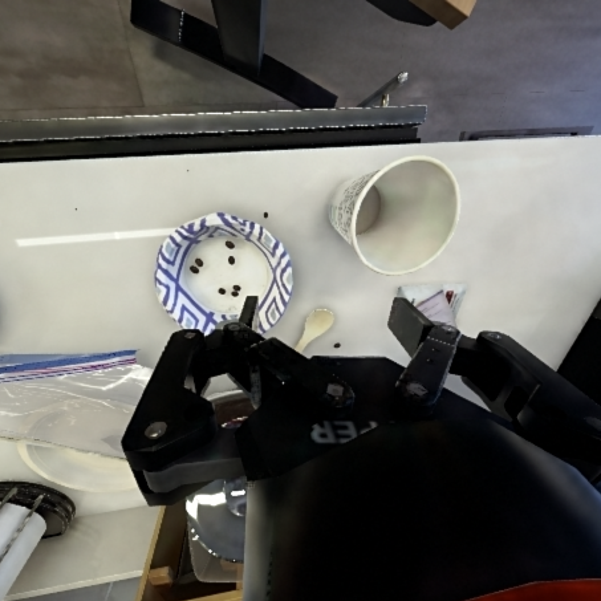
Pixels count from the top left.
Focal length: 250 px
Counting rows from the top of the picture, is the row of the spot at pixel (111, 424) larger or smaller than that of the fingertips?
Larger
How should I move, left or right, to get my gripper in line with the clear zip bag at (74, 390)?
Left
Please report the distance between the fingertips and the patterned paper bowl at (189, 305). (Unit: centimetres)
19.6 centimetres
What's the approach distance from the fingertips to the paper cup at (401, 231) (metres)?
0.107 metres
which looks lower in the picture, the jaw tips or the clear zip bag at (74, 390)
The clear zip bag at (74, 390)
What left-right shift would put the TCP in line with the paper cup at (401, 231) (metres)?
Right: 0.096 metres
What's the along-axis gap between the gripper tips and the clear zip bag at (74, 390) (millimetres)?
74 millimetres
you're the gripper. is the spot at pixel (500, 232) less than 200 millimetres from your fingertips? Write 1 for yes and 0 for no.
0
